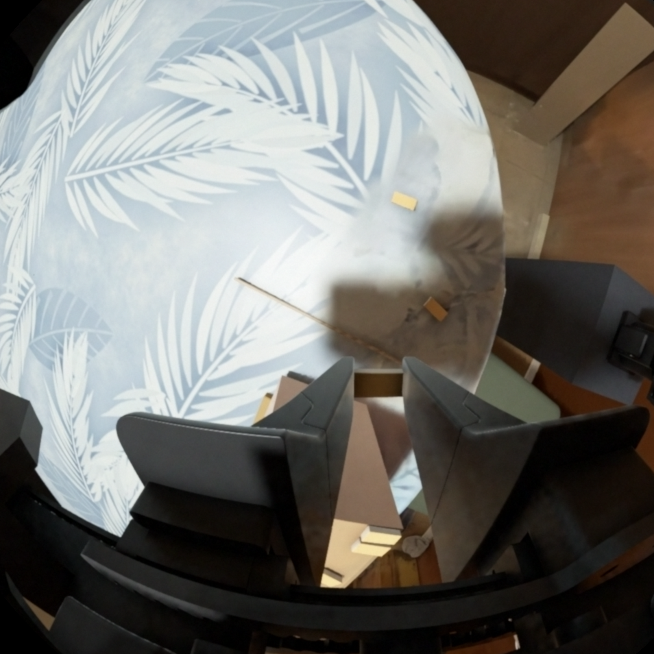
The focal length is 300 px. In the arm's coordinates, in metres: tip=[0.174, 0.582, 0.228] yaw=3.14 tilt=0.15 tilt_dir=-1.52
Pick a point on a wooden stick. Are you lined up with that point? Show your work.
Wooden stick: at (294, 308)
Where the gripper would land: (367, 305)
Error right in the image ≈ -0.062 m
Error up in the image ≈ -0.002 m
Image right, in the arm's axes = (cos(yaw), sin(yaw)) = (cos(3.14), sin(3.14)) = (-1.000, 0.002)
Image up, in the arm's axes = (-sin(yaw), cos(yaw)) = (-0.002, -1.000)
Move = error right × image right + error up × image up = -0.062 × (-1.000, 0.002) + (-0.002) × (-0.002, -1.000) = (0.062, 0.002) m
New position = tip + move = (0.174, 0.582) + (0.062, 0.002) = (0.236, 0.584) m
Length of the move = √(0.062² + 0.002²) = 0.062 m
Lined up (within 0.02 m)? 0.062 ≥ 0.02, so no
